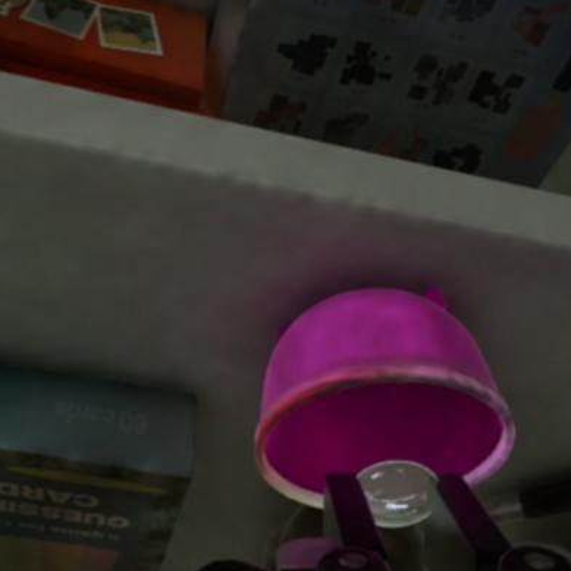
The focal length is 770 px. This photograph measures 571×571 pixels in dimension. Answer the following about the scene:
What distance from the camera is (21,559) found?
229 millimetres

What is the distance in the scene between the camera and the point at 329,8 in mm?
374

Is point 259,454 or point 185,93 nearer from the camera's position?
point 259,454

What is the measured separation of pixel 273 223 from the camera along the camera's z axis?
0.564ft

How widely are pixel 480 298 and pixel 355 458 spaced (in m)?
0.052

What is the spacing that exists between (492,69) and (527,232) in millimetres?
248

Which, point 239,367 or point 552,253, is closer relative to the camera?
point 552,253

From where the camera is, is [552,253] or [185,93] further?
[185,93]

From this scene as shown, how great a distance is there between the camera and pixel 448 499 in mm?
153

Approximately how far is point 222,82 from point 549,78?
0.168 meters

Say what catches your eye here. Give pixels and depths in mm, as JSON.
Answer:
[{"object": "magenta cup", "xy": [344, 408], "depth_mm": 208}, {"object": "clear sphere", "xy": [401, 483], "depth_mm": 157}]

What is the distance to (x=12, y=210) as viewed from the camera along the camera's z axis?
0.165m

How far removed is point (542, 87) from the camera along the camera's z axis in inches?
16.24

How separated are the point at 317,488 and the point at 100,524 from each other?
0.067m

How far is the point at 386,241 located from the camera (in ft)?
0.582

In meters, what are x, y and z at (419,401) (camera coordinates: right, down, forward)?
(0.035, 0.031, 0.205)

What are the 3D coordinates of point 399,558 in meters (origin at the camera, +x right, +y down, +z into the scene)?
(0.034, 0.082, 0.227)

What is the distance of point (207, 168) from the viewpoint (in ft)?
0.529
